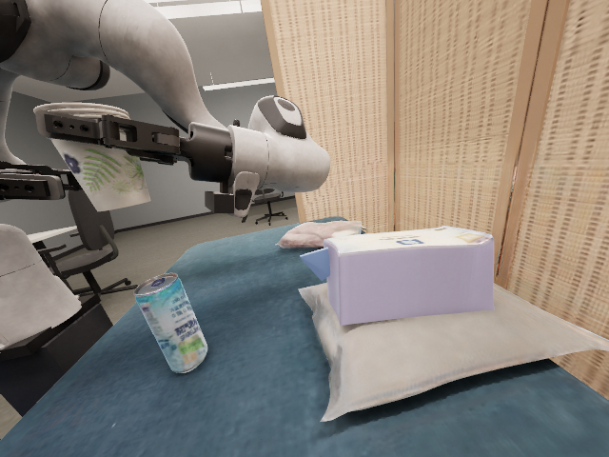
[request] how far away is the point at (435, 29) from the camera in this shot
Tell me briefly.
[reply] The camera is 0.659 m from the point at (435, 29).
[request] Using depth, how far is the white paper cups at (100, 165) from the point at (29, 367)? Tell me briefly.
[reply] It's about 0.566 m.
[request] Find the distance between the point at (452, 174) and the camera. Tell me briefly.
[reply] It's 0.702 m away.
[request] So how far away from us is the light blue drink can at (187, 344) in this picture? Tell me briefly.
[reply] Approximately 0.300 m.
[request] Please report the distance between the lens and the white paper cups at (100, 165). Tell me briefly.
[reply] The camera is 0.211 m from the white paper cups at (100, 165).
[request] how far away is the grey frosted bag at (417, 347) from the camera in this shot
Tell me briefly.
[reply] I'd say 0.241 m.
